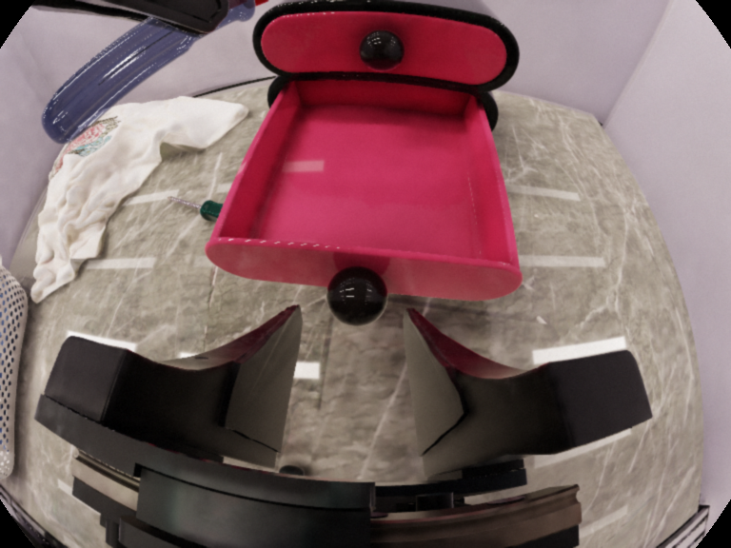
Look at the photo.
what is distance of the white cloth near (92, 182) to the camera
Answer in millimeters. roughly 255 mm
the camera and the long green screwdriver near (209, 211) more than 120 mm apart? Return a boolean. true
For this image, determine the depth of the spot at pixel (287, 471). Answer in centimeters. roughly 17.2 cm
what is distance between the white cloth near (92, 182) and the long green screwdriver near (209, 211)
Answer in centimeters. roughly 20.8 cm
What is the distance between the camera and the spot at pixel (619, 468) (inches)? roughly 6.7 in
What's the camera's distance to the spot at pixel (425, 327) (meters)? roughly 0.114 m
